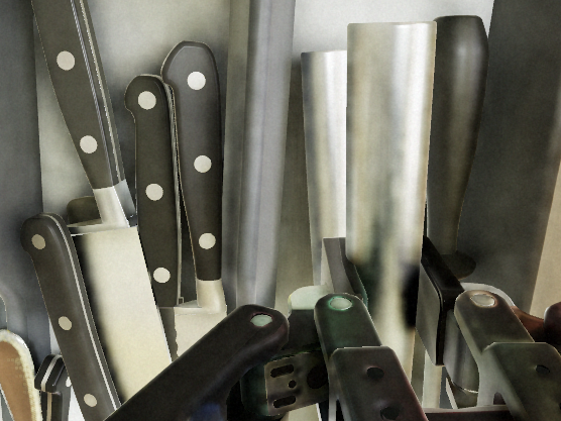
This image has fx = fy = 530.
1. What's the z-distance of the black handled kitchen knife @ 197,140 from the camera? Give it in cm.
21 centimetres
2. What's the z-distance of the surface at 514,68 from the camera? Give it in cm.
21 centimetres
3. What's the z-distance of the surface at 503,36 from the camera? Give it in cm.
21 centimetres
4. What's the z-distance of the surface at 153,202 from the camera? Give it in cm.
23 centimetres
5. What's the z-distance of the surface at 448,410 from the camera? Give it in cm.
9 centimetres
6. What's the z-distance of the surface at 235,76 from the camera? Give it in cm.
21 centimetres
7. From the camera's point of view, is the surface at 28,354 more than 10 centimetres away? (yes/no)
yes
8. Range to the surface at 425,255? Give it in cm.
15 centimetres
